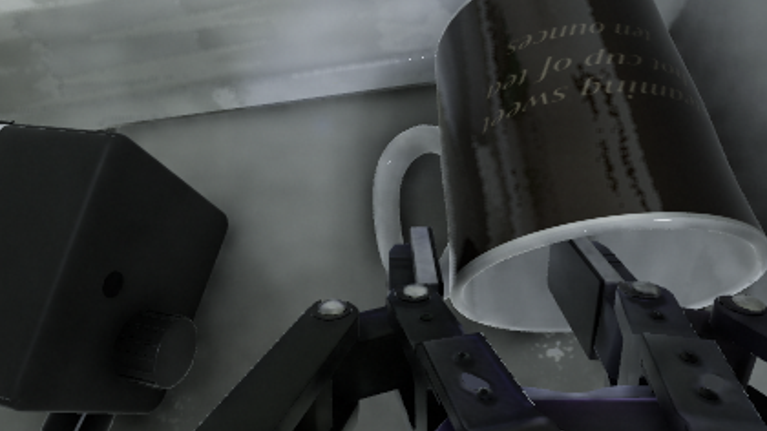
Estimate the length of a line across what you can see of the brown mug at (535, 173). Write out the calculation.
Actual size ≈ 12.1 cm
Edge pixels: (378, 248), (699, 96)
Size in the image = √((699 - 378)² + (248 - 96)²) = 355 px
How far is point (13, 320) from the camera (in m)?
0.154
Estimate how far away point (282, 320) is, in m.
0.220
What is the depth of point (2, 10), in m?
0.249
